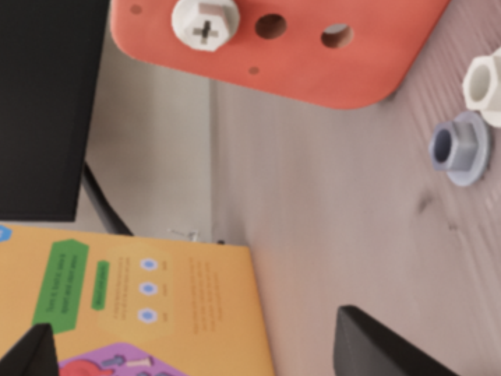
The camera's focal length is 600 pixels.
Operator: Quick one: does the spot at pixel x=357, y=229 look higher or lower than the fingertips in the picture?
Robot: higher
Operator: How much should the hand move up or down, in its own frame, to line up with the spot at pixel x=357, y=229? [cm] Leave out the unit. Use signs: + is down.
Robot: 12.8
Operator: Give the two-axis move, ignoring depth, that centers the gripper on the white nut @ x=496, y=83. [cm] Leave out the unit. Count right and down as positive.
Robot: (12.2, -0.3)
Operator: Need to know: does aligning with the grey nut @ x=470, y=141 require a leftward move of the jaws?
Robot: no
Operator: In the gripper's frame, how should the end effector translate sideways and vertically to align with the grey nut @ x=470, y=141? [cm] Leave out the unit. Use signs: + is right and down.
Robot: (12.4, 2.6)
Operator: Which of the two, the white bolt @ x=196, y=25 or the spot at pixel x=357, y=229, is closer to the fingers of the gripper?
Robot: white bolt @ x=196, y=25
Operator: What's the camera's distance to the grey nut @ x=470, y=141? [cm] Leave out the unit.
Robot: 24.7
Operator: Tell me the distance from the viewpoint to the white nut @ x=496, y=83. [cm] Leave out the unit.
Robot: 22.3
